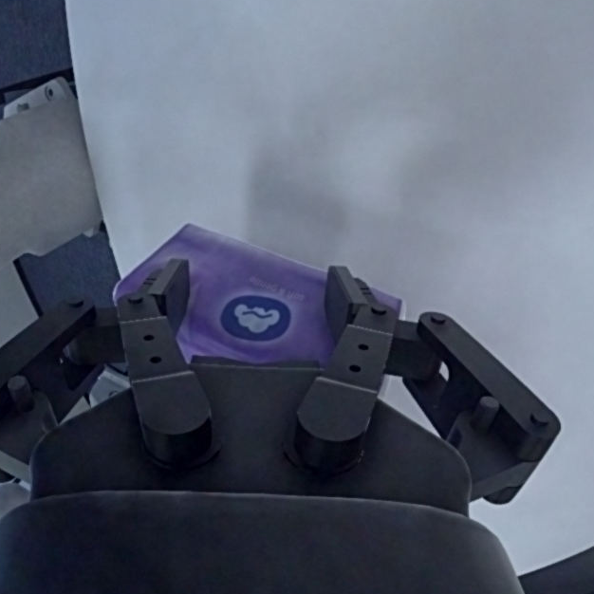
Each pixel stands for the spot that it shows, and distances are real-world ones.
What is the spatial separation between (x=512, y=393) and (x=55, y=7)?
1.75 m

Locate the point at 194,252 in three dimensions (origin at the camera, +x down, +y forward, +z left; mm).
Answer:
(-21, 169, 49)

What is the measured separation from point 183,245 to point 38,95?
0.29 m

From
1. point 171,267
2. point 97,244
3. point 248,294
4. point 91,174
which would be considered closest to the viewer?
point 171,267

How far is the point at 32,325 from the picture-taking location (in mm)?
82

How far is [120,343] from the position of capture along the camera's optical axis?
10.2cm

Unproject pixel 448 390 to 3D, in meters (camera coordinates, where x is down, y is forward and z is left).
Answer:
(0.027, 0.093, -0.042)

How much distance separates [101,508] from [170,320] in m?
0.10

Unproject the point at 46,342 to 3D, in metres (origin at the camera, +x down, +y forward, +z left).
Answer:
(0.014, 0.077, 0.063)

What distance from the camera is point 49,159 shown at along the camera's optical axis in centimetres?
24.2

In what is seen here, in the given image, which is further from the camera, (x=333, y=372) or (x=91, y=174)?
(x=91, y=174)

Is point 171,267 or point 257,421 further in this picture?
point 171,267

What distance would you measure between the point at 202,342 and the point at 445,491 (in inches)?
4.35

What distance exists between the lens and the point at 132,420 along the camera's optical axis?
0.205 ft

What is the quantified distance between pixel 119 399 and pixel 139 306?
0.130 feet

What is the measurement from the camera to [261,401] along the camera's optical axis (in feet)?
0.24

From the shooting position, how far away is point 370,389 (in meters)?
0.07

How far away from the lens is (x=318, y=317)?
6.10 inches

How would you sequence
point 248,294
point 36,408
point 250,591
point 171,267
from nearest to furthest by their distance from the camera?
point 250,591, point 36,408, point 171,267, point 248,294

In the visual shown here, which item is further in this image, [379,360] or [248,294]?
[248,294]

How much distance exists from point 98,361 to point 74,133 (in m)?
0.27

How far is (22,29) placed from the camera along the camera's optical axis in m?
1.00

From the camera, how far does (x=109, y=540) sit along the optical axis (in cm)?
2.1
